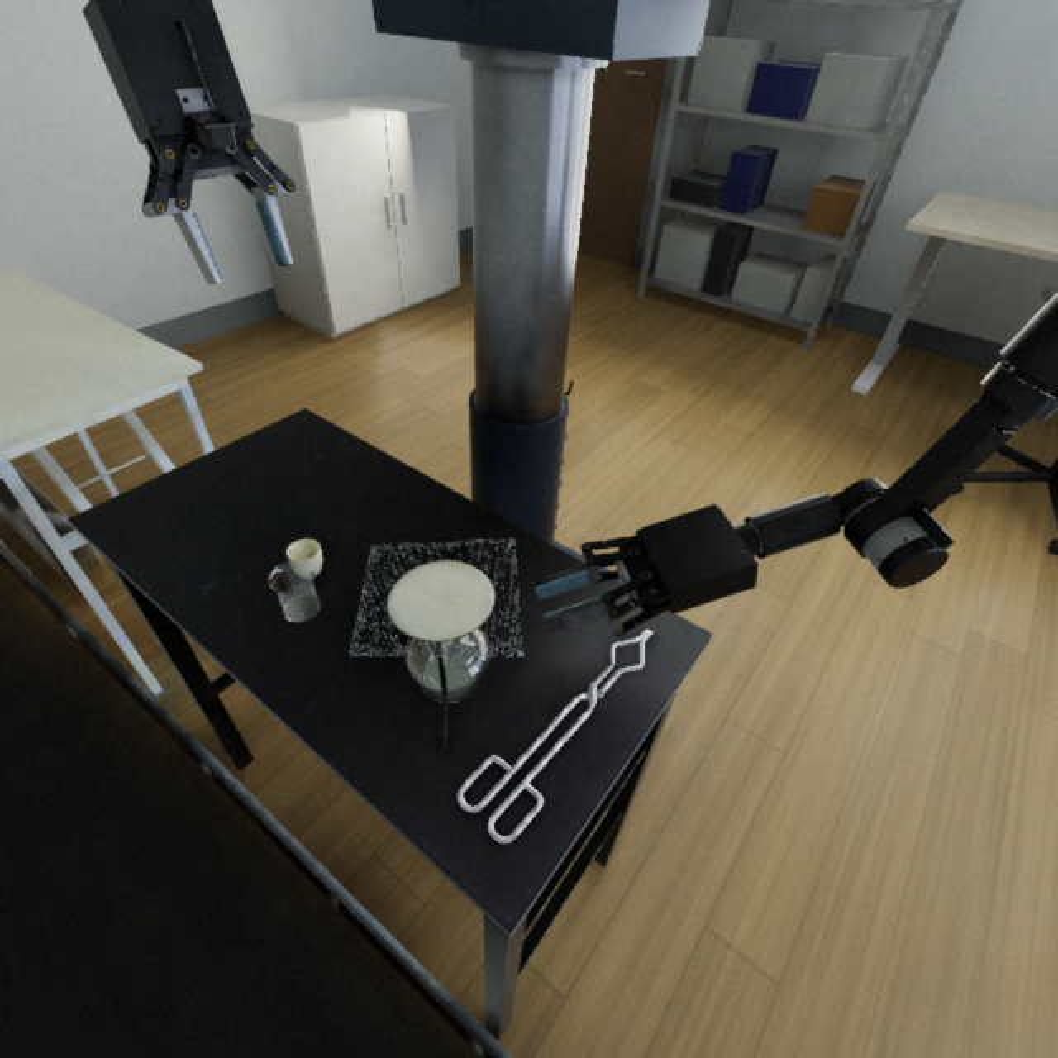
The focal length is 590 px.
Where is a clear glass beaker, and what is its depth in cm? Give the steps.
Location: (296, 574)
Edge pixels: (287, 562), (302, 621)
Apparent span = √((302 − 287)² + (621 − 562)²) = 61 px
Real span ≈ 7.4 cm
Distance from the camera = focal length × real span ÷ apparent span = 590 × 7.4 ÷ 61 = 71.6 cm
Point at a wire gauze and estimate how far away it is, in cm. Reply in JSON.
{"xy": [452, 590], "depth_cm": 57.9}
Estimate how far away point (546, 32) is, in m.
0.538
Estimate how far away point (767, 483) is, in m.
2.221
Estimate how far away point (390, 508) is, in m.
0.885
